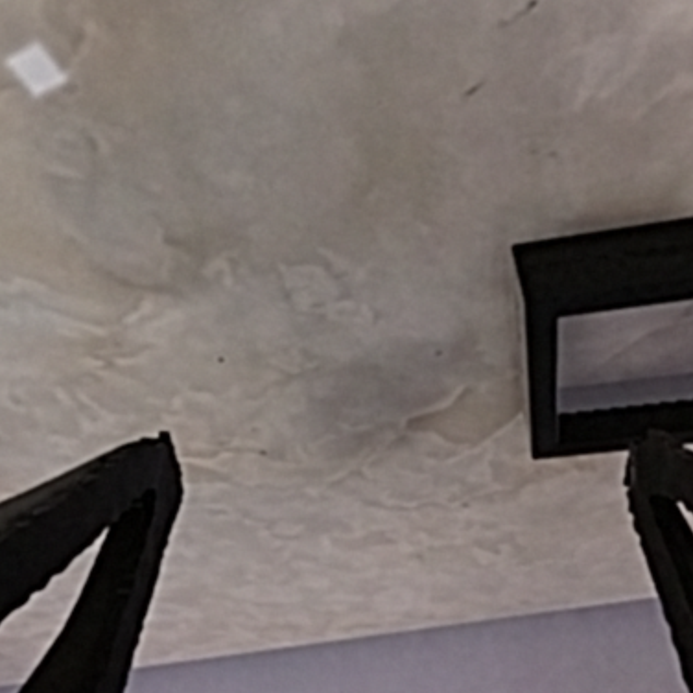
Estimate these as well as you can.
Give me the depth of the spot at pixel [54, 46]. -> The camera is 12.2 cm from the spot at pixel [54, 46].
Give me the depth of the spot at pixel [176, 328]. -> The camera is 18.0 cm from the spot at pixel [176, 328].
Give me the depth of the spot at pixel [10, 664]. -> The camera is 43.9 cm from the spot at pixel [10, 664].
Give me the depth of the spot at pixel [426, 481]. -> The camera is 23.7 cm from the spot at pixel [426, 481].
